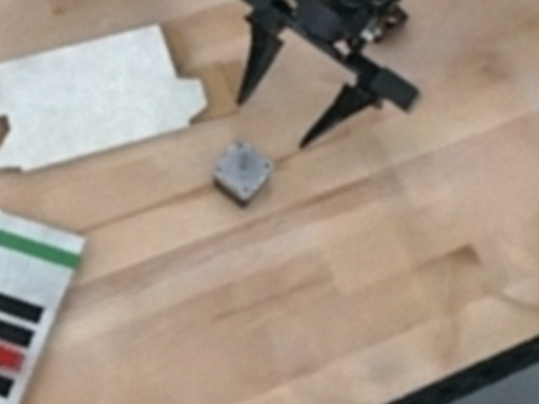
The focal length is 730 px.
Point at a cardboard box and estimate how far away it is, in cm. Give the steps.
Location: (87, 110)
Endpoints: (8, 118), (238, 61)
Size in the image = sqrt((238 - 8)^2 + (118 - 61)^2) = 237 px
Real size ≈ 23.1 cm
Distance = focal length * real size / size in the image = 730 * 23.1 / 237 = 71.2 cm
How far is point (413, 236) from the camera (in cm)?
66.5
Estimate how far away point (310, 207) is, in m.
0.68
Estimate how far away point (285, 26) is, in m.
0.63
